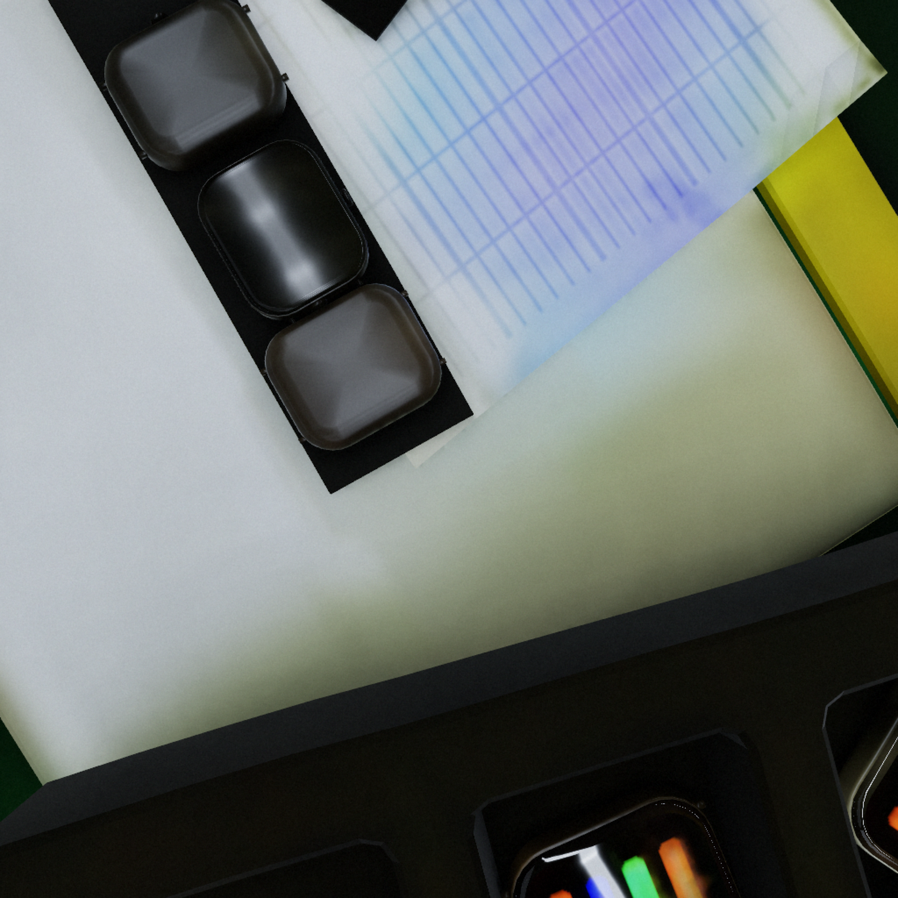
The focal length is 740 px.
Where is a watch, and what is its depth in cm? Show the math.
Position in the image: (332, 388)
Edges: (282, 402), (420, 324)
Apparent size = sqrt((420 - 282)^2 + (402 - 324)^2) = 159 px
Real size ≈ 4.8 cm
Depth = focal length * real size / apparent size = 740 * 4.8 / 159 = 22.3 cm
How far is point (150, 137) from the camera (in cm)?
22.0
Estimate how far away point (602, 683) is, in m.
0.149
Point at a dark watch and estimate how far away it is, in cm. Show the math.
Position in the image: (317, 253)
Edges: (226, 265), (348, 195)
Apparent size = sqrt((348 - 226)^2 + (265 - 195)^2) = 141 px
Real size ≈ 4.3 cm
Depth = focal length * real size / apparent size = 740 * 4.3 / 141 = 22.6 cm
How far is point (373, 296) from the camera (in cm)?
22.2
